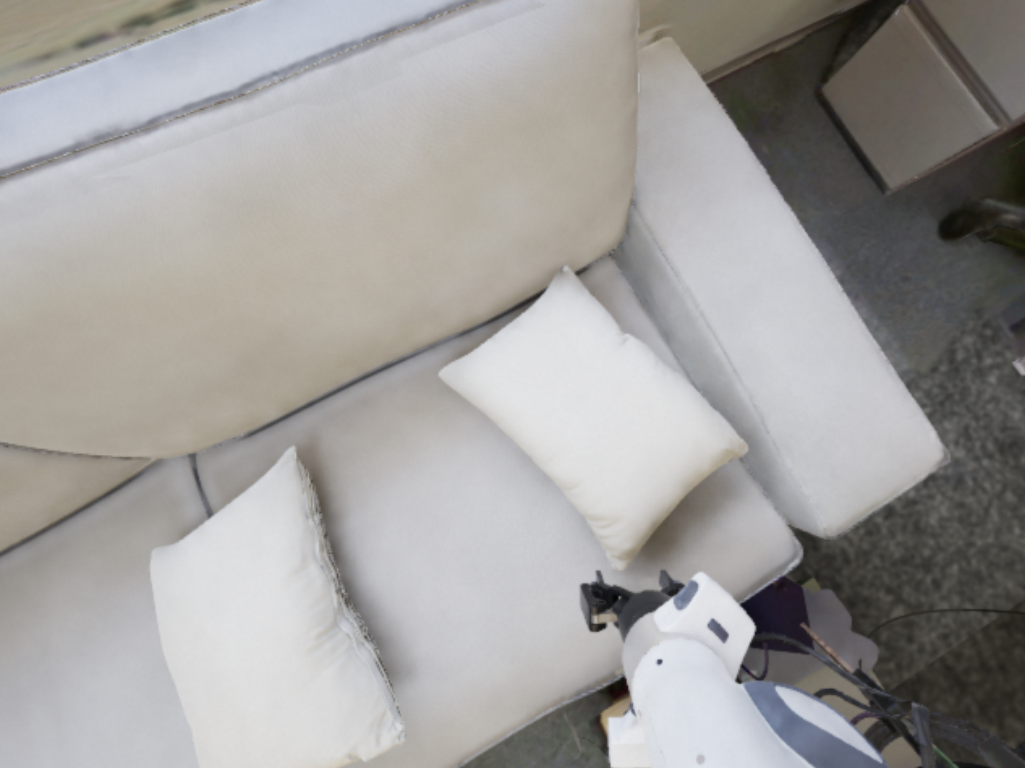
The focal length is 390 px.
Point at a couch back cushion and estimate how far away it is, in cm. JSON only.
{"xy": [183, 182], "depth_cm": 36.2}
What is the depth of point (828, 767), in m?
0.258
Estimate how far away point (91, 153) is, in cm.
33.4
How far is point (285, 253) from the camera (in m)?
0.433
